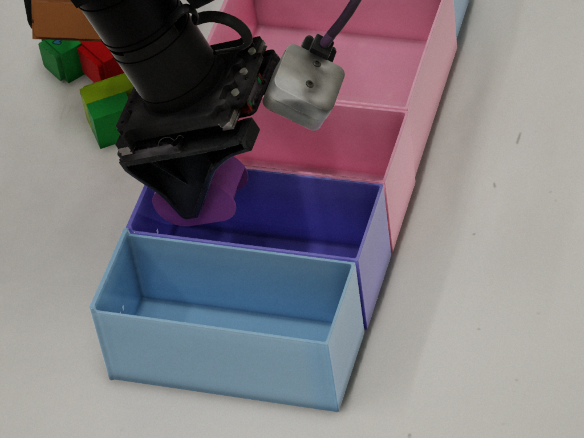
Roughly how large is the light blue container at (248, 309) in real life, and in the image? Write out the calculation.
Real size ≈ 18.7 cm
Opposite edges: (91, 300), (362, 340)
Apparent size = sqrt((362 - 91)^2 + (340 - 300)^2) = 274 px
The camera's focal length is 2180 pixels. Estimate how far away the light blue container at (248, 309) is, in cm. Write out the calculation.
Distance from the camera = focal length * real size / apparent size = 2180 * 18.7 / 274 = 148.8 cm
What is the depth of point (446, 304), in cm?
153.8
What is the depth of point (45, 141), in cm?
169.9
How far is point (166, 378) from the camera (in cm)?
150.6
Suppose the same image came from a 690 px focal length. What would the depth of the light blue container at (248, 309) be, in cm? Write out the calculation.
Distance from the camera = focal length * real size / apparent size = 690 * 18.7 / 274 = 47.1 cm
